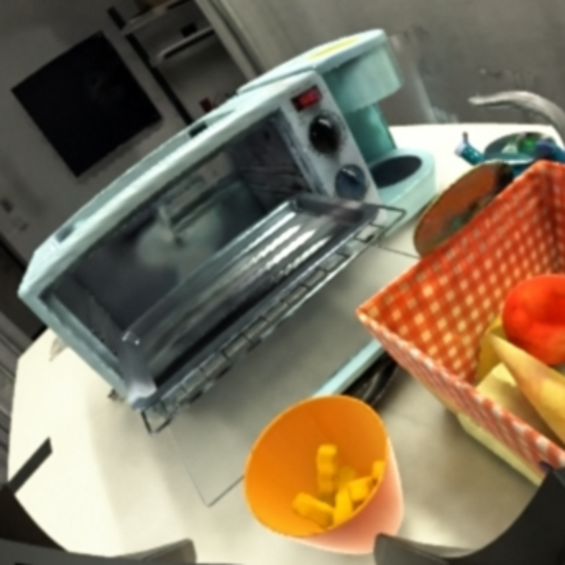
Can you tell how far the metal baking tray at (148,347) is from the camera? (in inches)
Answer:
13.0
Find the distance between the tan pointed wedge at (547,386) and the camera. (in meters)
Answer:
0.156
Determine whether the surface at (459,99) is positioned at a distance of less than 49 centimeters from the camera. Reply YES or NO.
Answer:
NO
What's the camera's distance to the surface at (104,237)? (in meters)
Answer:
0.311
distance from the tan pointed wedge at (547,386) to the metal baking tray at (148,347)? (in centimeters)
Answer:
28.9
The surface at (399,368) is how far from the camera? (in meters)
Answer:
0.307
